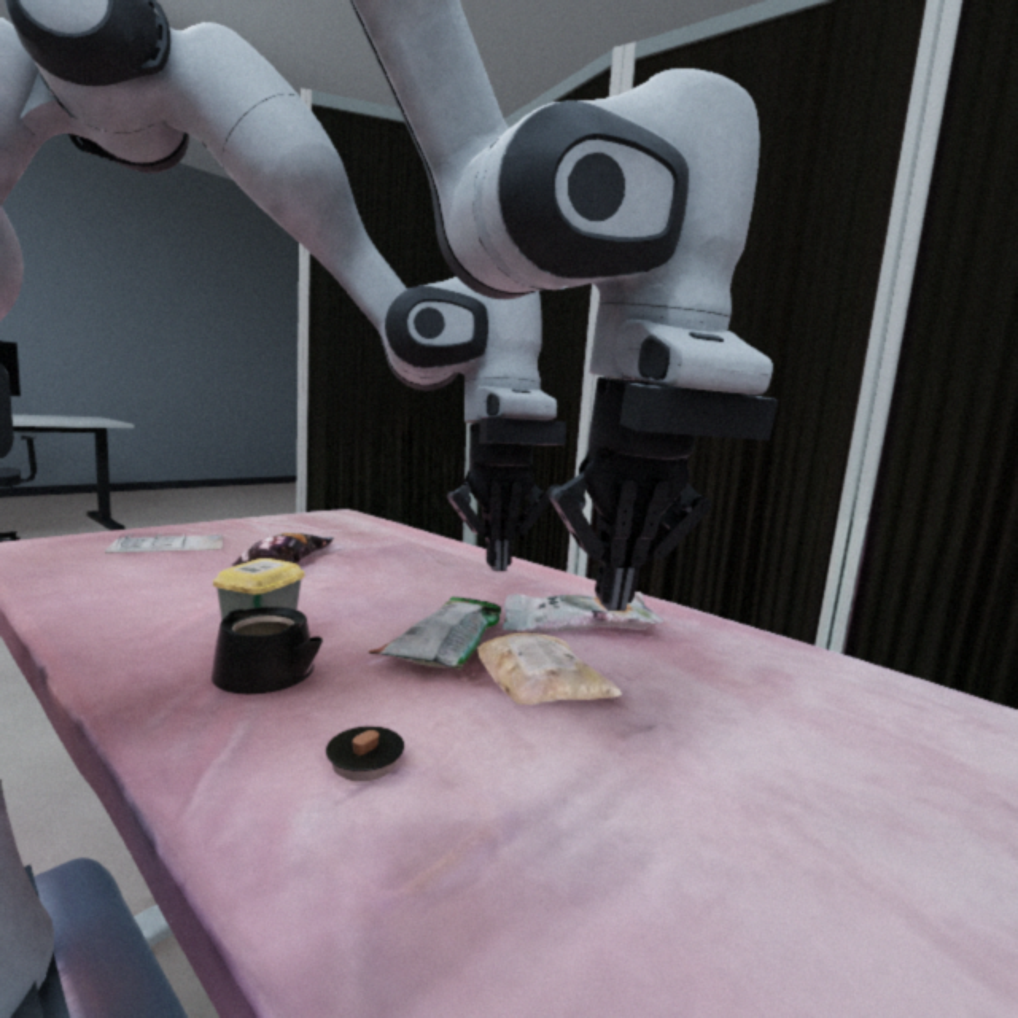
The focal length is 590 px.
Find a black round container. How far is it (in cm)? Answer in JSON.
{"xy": [242, 667], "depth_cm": 55.1}
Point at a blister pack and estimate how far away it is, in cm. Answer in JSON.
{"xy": [180, 541], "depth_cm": 102.6}
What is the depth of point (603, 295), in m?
0.390
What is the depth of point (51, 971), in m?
0.286
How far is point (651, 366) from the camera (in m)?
0.350
